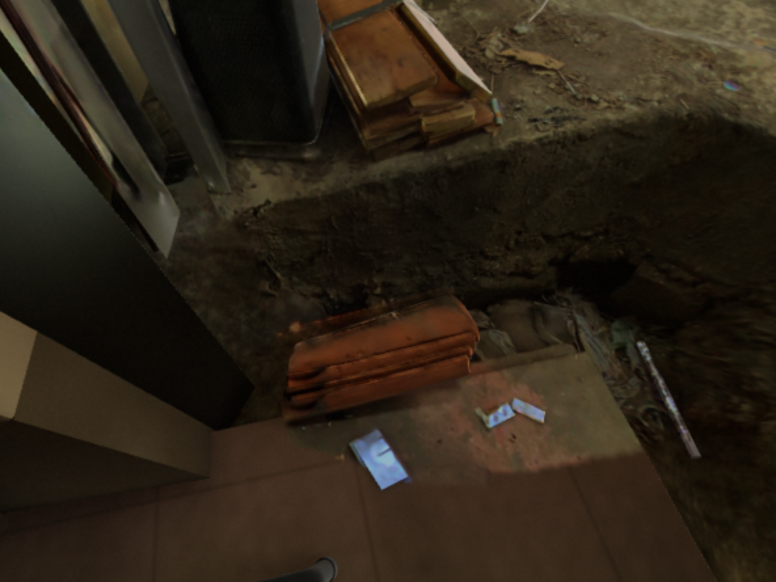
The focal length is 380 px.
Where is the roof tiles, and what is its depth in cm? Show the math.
Location: (300, 408)
Edge pixels: (280, 410), (469, 365)
Size in the image = sqrt((469 - 280)**2 + (410 - 365)**2) = 194 px
Actual size ~ 28.5 cm
Distance = focal length * actual size / size in the image = 380 * 28.5 / 194 = 55.8 cm
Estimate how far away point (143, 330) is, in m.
0.408
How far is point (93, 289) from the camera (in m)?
0.336
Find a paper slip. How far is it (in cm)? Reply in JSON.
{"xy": [375, 442], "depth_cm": 58.7}
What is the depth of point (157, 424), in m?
0.457
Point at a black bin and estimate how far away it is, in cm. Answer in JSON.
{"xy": [253, 42], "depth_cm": 44.4}
